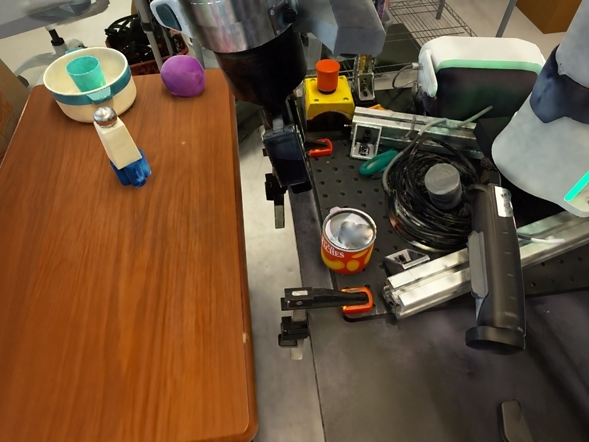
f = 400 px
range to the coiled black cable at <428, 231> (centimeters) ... 51.6
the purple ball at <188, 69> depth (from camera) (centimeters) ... 63.6
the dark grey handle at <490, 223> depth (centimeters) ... 45.8
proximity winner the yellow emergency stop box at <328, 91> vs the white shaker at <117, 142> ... white shaker
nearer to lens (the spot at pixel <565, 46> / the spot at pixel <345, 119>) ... spot at pixel <565, 46>
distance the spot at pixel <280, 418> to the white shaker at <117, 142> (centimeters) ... 87.2
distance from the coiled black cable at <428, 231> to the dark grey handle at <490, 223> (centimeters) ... 7.8
